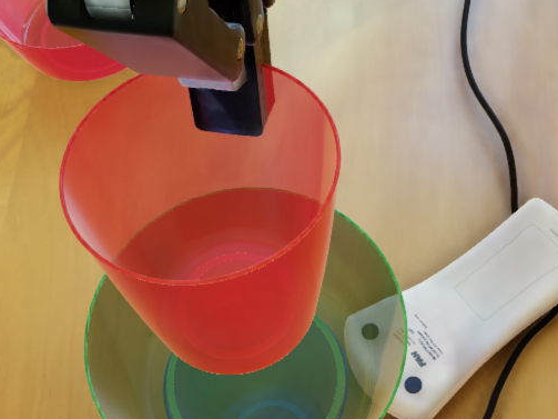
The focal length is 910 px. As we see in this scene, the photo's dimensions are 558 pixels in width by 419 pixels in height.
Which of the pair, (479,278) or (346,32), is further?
(346,32)

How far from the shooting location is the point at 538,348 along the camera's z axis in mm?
459

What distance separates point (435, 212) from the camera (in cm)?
50.2

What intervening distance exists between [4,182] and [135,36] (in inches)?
15.15

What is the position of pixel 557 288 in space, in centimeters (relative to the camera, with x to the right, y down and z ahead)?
(13.3, 3.8, 44.6)

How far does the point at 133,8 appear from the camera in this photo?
6.87 inches

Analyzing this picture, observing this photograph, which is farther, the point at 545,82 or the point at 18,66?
the point at 18,66

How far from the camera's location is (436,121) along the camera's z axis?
532 mm

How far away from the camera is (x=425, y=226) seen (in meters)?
0.498

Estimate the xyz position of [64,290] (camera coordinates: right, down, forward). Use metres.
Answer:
(-0.118, 0.045, 0.499)

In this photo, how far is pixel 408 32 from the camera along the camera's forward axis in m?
0.567

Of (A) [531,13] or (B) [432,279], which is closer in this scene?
(B) [432,279]

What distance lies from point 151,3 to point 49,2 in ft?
0.070

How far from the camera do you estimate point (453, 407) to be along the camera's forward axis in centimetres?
44.8

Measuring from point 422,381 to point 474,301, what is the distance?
0.052 meters

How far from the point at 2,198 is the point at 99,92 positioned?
90 mm

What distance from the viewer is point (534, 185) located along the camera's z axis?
50.5 cm
